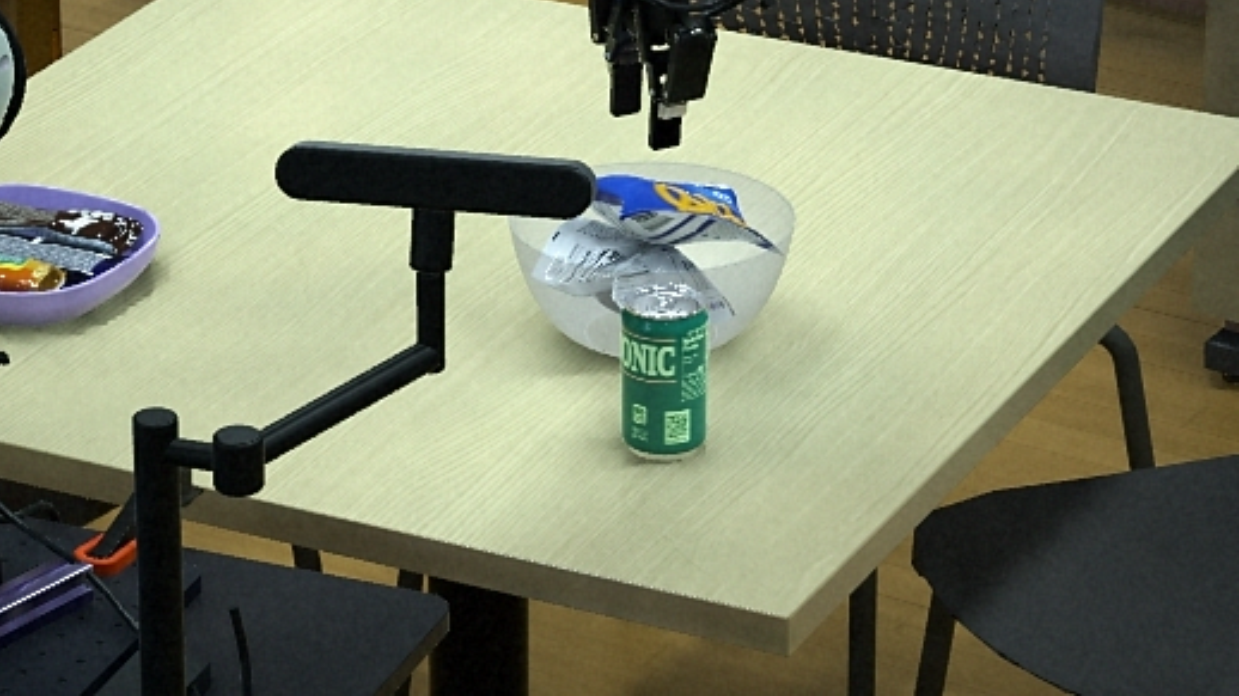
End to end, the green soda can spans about 0.12 metres.
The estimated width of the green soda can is 0.06 metres.
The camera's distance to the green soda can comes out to 3.44 metres.
